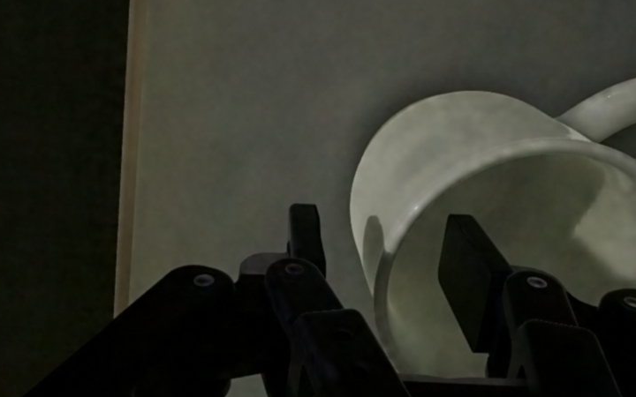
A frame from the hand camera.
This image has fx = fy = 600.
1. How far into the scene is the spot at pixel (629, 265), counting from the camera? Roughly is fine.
approx. 7 inches
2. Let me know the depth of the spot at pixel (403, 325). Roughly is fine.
approx. 8 inches
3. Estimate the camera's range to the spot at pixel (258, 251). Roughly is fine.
approx. 10 inches
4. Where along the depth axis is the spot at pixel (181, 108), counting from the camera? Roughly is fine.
approx. 9 inches
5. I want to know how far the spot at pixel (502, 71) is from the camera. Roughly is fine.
approx. 10 inches
